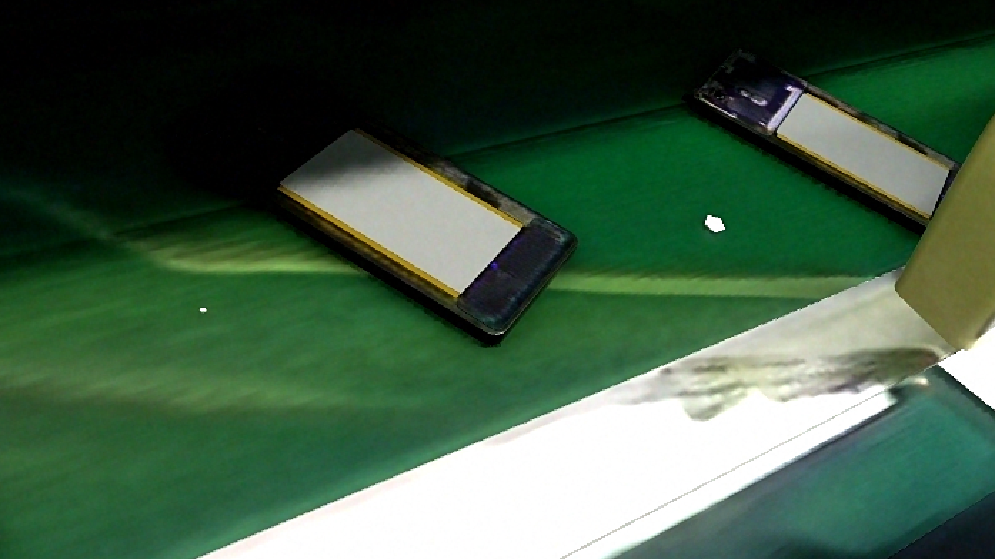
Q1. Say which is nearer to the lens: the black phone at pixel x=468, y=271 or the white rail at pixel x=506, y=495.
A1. the white rail

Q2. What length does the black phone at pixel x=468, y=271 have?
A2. roughly 16.0 cm

